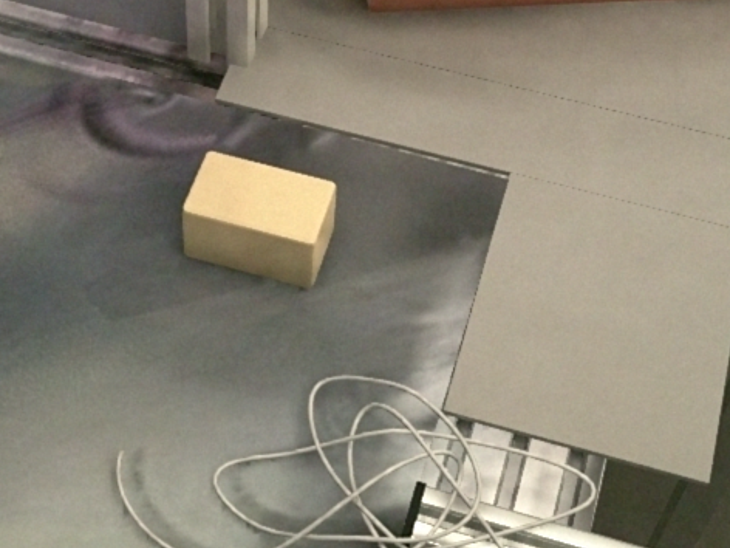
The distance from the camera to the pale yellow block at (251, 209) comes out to 82.3 cm.
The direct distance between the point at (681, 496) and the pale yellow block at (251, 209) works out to 59.1 cm.
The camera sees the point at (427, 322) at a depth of 84.2 cm.
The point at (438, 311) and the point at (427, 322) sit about 0.9 cm from each other.
